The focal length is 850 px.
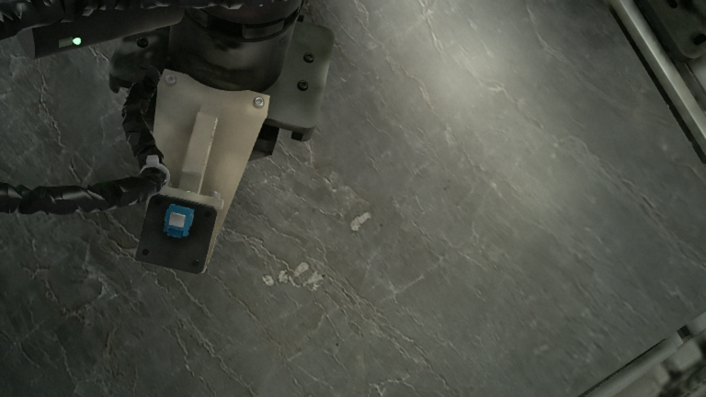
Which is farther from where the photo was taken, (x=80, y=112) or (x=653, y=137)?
(x=653, y=137)

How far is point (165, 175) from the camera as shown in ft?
1.16

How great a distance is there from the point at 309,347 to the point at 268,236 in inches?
2.85

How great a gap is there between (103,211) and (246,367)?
127mm

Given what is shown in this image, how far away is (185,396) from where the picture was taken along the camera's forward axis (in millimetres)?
503

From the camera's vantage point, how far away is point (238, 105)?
40.0cm

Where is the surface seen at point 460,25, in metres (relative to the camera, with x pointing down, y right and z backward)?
(-0.116, 0.072, -0.570)

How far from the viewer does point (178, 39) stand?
1.278ft

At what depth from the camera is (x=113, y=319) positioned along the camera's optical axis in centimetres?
50.3

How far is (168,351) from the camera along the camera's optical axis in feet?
1.66

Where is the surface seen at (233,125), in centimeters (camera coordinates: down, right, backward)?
(-3.4, -5.6, -40.0)

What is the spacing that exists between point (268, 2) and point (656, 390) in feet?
1.48

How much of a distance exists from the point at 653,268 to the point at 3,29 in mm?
440

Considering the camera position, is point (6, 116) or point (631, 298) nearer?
point (6, 116)

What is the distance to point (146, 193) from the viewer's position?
338mm

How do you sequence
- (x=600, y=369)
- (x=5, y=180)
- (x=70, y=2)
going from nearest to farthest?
(x=70, y=2), (x=5, y=180), (x=600, y=369)

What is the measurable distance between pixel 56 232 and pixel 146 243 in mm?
160

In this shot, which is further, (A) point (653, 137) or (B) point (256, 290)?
(A) point (653, 137)

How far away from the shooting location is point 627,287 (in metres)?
0.56

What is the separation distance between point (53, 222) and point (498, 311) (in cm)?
27.9

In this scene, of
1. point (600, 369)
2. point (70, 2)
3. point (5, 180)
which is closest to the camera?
point (70, 2)

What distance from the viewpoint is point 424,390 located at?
1.730 feet

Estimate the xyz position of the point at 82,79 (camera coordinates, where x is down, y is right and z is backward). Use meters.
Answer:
(-0.073, -0.166, -0.522)
